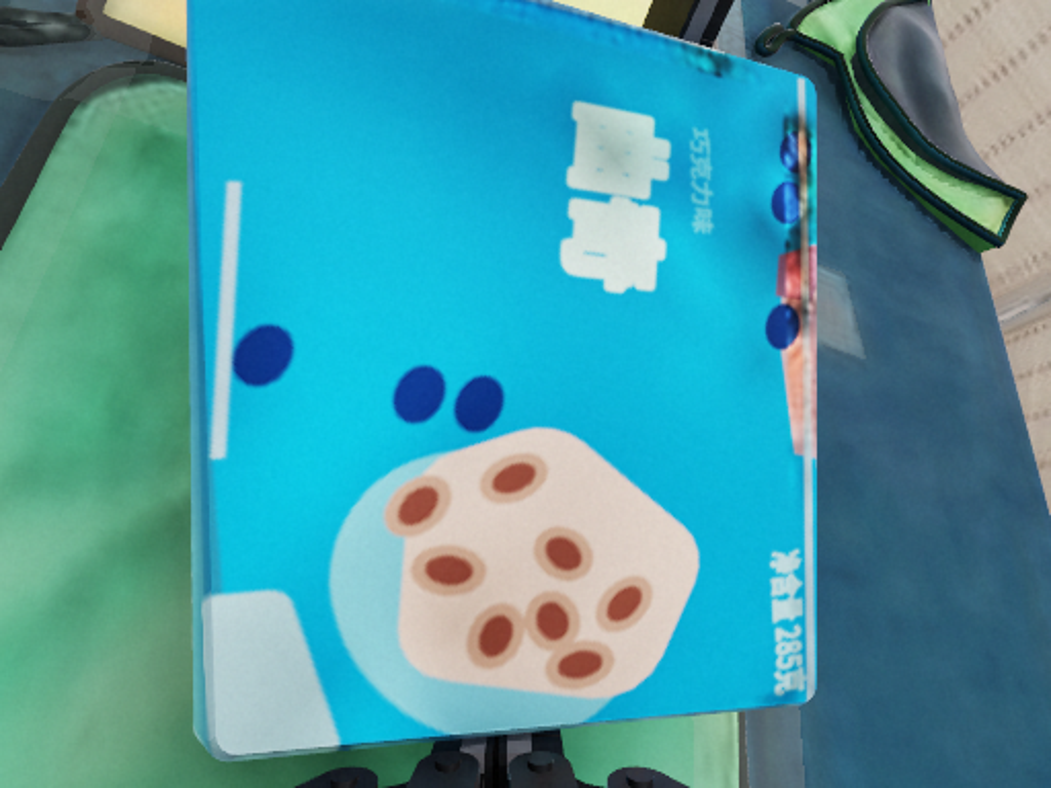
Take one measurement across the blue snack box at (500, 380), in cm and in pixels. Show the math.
Real span ≈ 14.2 cm
Opposite edges: (188, 380), (816, 380)
Span in pixels = 816 - 188 = 628 px
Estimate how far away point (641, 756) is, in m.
0.227
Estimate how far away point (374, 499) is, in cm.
12.7
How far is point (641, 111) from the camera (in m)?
0.157
